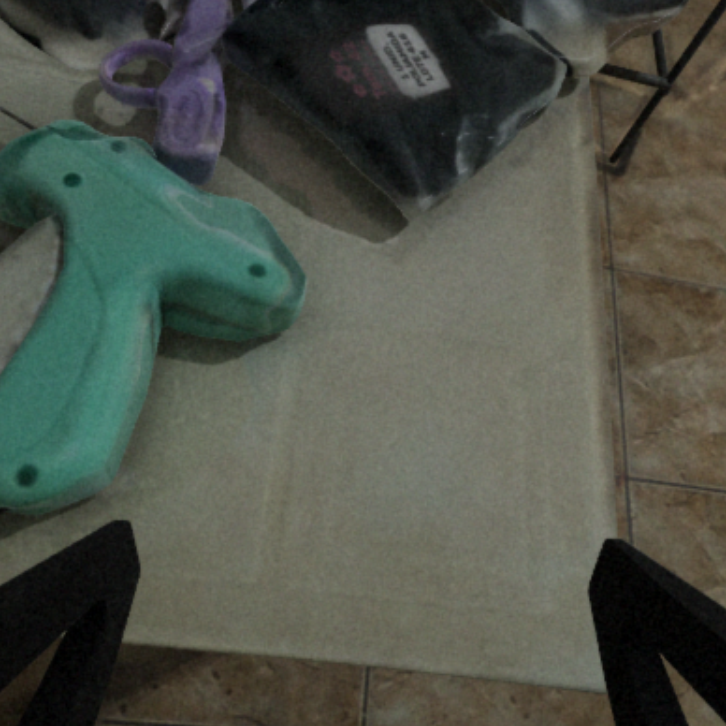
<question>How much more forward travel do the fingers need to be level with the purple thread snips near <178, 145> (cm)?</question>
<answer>16.1</answer>
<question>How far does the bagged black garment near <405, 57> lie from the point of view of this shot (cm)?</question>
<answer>25.9</answer>
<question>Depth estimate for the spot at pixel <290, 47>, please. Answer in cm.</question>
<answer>24.1</answer>
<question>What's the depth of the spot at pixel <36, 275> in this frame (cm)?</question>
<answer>19.5</answer>
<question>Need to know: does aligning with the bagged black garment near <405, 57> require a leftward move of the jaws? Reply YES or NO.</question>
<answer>NO</answer>
